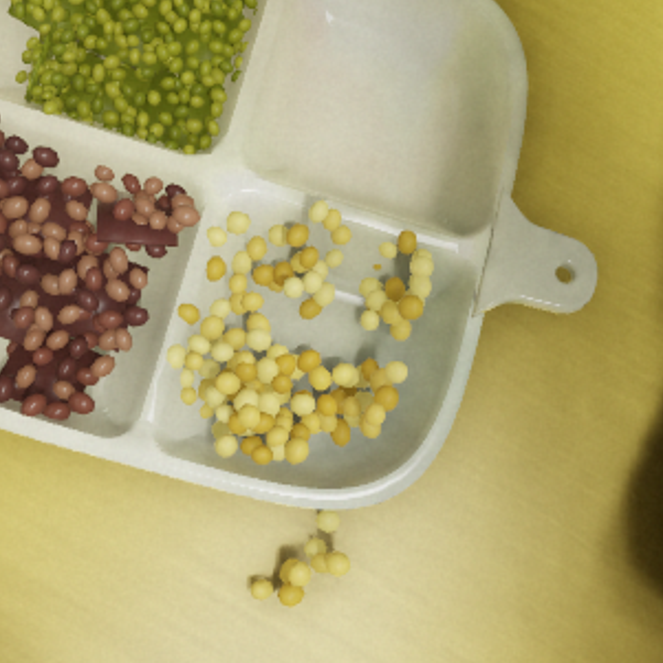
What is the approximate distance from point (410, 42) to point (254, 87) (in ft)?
0.187

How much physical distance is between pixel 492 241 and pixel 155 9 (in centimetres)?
12.0

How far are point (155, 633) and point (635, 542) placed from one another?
0.143m

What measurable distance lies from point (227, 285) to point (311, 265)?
0.084 ft

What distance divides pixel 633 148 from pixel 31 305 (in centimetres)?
19.4

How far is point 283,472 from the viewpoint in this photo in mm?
253

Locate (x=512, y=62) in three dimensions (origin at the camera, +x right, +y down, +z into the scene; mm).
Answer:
(54, -80, 268)

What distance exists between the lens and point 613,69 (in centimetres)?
29.8

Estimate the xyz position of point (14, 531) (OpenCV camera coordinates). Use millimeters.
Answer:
(-88, 55, 251)

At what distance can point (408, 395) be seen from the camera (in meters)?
0.266

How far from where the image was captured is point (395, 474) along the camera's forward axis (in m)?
0.250

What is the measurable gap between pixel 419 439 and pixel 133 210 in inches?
3.96

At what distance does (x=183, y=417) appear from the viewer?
0.253m

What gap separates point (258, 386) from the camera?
25.4 cm

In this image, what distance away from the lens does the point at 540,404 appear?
28.3 centimetres

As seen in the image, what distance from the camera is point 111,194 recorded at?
0.245 metres

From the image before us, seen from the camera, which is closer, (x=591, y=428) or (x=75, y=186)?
(x=75, y=186)

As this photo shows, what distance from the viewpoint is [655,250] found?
29.5 cm

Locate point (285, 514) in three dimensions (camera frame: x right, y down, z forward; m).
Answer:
(-0.014, 0.052, 0.266)
